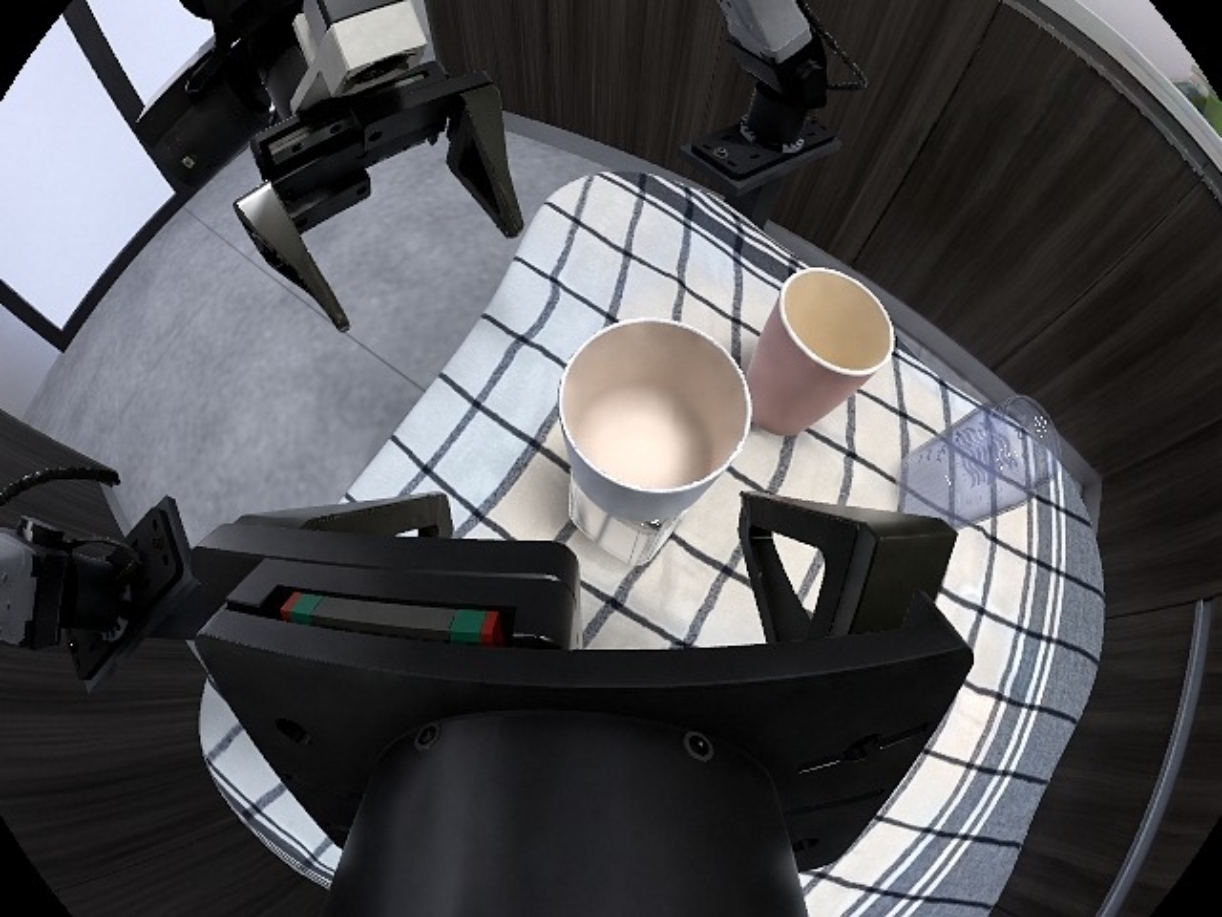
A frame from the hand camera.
Quick check: width of the white cup near 613,400? Measure in mm. Reply in plain English.
The breadth of the white cup near 613,400 is about 75 mm.

I need to know which is nearer the camera, the white cup near 613,400 or the pink cup near 783,407. Reply in plain English.
Of the white cup near 613,400 and the pink cup near 783,407, the camera is closer to the white cup.

how far away is the clear blue plastic bottle near 999,444 from the camera in this shot
Measure in mm. Reply in plain English.
The clear blue plastic bottle near 999,444 has a depth from the camera of 216 mm.

